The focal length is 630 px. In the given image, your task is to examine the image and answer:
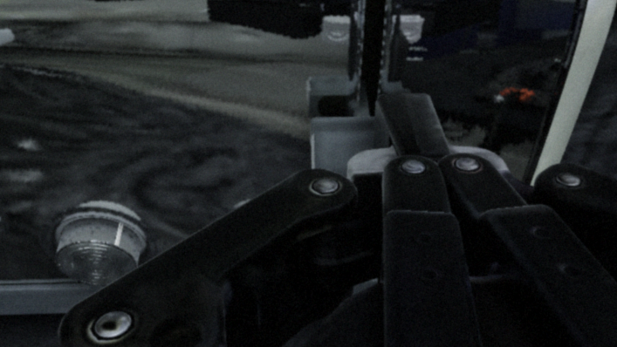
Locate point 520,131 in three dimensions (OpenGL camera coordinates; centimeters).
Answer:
(6.6, 1.3, -19.5)

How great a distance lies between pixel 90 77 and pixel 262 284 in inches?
3.89

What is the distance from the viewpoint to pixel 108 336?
0.09 metres

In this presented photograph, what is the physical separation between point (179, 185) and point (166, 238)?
28 mm

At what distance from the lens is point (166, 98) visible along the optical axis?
182 millimetres

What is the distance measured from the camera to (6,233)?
22.0 cm

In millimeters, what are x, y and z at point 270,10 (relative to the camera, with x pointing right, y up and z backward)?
(-10, 43, -167)

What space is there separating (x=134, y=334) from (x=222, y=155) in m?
0.12

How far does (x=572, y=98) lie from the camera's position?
0.634 ft

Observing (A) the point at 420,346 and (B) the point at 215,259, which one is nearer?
(A) the point at 420,346

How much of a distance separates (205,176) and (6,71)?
2.55 inches

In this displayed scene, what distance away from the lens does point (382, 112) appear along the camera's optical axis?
15.7cm

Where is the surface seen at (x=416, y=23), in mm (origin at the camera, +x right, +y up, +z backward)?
(29, 41, -170)

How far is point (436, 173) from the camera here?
123 mm

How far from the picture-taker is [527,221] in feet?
0.33

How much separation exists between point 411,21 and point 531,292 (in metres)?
0.10

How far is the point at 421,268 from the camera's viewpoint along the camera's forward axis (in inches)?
3.59

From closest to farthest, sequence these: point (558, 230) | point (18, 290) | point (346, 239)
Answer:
point (558, 230), point (346, 239), point (18, 290)

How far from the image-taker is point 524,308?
0.09 m

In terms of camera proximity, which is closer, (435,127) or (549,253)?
(549,253)

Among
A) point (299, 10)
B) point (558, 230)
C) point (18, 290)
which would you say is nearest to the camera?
point (558, 230)

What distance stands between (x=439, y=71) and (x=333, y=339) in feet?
0.36

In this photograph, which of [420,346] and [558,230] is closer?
[420,346]
